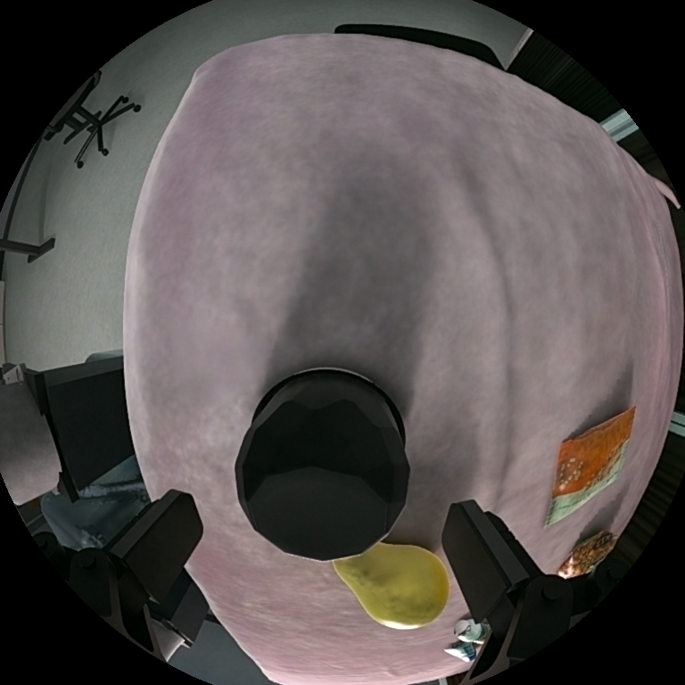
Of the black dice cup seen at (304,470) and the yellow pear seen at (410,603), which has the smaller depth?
black dice cup
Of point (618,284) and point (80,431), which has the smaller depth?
point (618,284)
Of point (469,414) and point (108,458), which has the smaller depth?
point (469,414)
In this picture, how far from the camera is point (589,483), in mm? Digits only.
125
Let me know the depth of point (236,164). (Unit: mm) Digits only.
123
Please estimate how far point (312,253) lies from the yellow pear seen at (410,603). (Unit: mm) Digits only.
217
